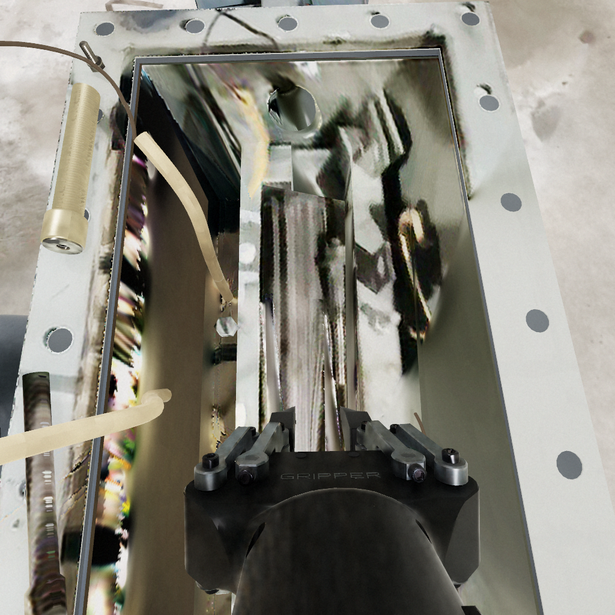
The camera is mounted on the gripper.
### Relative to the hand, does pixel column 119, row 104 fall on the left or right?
Left

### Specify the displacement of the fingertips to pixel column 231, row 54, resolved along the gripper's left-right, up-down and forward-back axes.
6 centimeters to the left, 26 centimeters up, 4 centimeters forward

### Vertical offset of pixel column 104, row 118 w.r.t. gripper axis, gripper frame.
20 centimeters up

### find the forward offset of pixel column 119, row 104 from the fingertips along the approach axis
3 centimeters

